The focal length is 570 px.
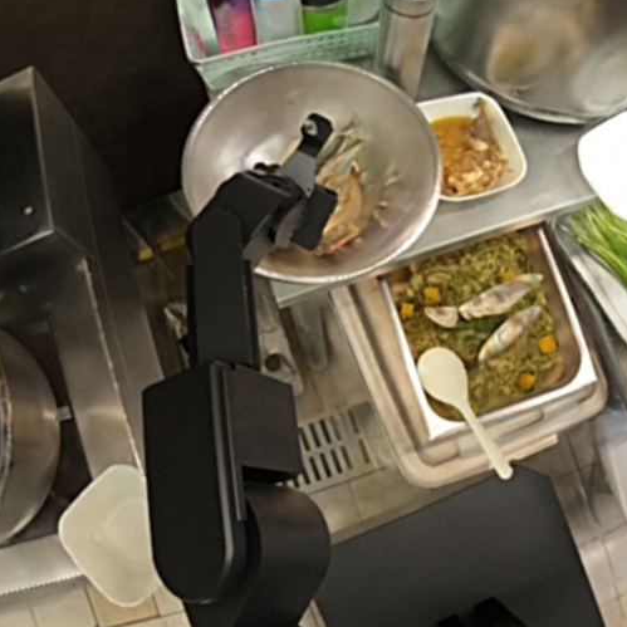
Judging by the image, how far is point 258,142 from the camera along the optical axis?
0.720m

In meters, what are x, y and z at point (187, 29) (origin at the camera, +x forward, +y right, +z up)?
(0.736, -0.181, 0.403)

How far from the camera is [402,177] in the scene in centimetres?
69.1

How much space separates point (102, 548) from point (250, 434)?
16.45 inches

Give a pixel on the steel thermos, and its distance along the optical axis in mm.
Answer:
[411, 1], 548 mm

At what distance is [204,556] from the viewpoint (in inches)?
13.66

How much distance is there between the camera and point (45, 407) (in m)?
0.664

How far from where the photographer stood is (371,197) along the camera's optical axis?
718 mm

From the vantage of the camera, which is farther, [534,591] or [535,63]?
[534,591]

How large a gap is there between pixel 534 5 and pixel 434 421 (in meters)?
0.535

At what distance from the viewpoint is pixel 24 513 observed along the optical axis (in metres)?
0.624

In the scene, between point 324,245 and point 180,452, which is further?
point 324,245

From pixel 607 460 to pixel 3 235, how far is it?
1.119 m

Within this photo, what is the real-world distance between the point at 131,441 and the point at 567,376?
2.016 feet

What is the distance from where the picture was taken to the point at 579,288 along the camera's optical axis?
836mm

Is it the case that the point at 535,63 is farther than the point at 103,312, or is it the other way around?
the point at 103,312

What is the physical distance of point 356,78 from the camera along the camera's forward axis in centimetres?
66.3

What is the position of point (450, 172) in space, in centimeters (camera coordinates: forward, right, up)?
(71.4, 17.6, 18.3)
